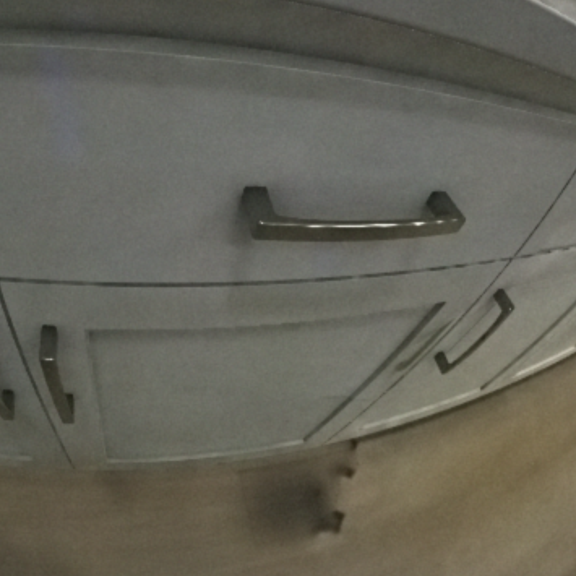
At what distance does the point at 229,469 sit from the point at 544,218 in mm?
769

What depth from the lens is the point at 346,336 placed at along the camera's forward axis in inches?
18.13

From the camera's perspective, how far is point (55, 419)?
1.511 feet

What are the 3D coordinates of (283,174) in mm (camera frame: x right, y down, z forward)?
(-2, -63, 235)

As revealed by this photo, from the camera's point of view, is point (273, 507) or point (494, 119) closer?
point (494, 119)

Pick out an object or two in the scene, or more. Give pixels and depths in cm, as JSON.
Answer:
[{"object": "cupboard door", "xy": [445, 370], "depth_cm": 57.5}, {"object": "kitchen drawer", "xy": [260, 167], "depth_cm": 22.7}]

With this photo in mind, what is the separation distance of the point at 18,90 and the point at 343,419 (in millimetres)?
694

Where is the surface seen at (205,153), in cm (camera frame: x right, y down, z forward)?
(-4.2, -6.8, 20.8)

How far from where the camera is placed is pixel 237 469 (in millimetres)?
887

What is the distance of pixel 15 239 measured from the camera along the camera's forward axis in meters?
0.22

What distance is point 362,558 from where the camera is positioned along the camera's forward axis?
82.7cm

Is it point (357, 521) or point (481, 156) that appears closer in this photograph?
point (481, 156)

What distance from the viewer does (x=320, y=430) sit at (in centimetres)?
75.3

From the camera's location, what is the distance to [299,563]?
791 millimetres

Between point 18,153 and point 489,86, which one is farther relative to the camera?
point 489,86

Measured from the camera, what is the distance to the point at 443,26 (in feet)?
0.55

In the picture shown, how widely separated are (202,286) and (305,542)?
0.77 meters

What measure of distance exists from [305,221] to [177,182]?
0.236 feet
